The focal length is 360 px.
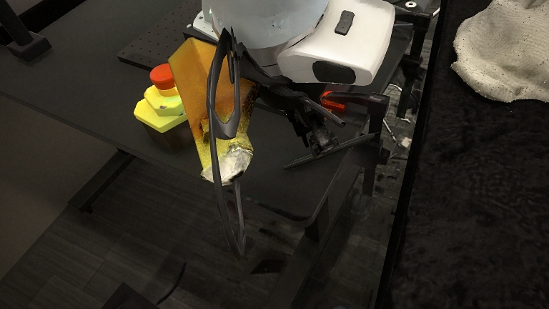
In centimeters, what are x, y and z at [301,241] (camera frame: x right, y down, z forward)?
(8.7, 28.3, 115.9)

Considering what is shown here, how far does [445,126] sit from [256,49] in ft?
1.00

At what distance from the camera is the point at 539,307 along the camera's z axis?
30.9cm

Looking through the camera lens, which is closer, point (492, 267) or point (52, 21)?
point (492, 267)

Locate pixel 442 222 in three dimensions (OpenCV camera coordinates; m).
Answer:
(0.174, 0.071, 0.368)

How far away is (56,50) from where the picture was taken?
76.7 centimetres

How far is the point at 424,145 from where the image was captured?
0.43 metres

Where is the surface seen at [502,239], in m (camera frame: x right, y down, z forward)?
(0.224, 0.084, 0.349)

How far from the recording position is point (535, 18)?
0.46 metres

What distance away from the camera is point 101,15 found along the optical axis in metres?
0.84

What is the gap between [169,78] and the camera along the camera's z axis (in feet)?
1.55

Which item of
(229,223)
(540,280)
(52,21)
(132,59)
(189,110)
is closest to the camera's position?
(229,223)

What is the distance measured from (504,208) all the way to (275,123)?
31.4cm

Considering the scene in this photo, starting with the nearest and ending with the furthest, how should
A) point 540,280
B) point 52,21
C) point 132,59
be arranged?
point 540,280, point 132,59, point 52,21

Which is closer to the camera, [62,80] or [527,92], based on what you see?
[527,92]

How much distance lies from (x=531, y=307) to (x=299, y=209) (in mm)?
245

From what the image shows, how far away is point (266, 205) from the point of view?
0.46 metres

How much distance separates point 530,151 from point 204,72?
376 millimetres

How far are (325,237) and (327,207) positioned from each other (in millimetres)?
127

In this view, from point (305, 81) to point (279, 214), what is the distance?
22.2 cm

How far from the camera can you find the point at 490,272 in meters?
0.33

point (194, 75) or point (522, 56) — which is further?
point (522, 56)

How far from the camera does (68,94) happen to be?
66.3 cm
